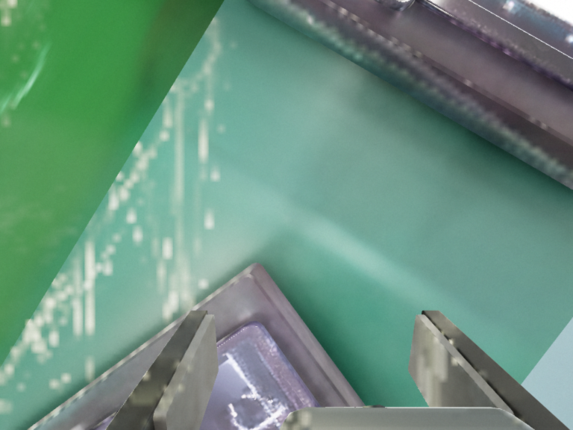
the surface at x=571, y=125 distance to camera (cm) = 12.3
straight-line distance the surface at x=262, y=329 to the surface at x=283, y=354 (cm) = 2.0
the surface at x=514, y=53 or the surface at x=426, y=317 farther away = surface at x=514, y=53
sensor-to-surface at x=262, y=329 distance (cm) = 12.9
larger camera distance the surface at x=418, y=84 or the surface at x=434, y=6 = surface at x=418, y=84
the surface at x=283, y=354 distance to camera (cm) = 13.2
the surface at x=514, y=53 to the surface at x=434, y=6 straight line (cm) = 4.9
